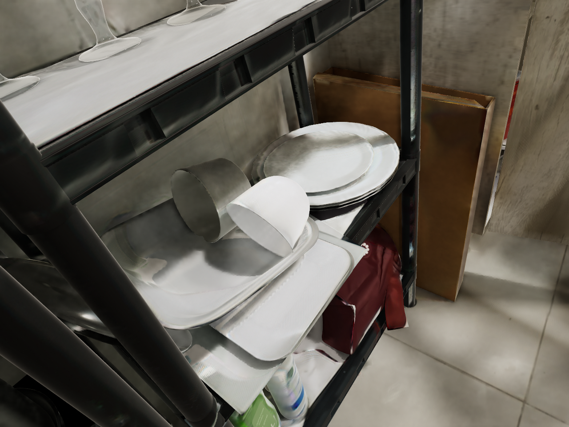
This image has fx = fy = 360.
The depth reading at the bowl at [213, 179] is fifty-one centimetres.
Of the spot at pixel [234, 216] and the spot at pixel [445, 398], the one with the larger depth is the spot at pixel [445, 398].
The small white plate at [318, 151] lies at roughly seventy-three centimetres from the camera.
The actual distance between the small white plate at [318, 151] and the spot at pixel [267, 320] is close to thirty-seven centimetres.
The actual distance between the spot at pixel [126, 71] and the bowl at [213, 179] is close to twenty-one centimetres.
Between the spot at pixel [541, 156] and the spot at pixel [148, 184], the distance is seventy-seven centimetres.
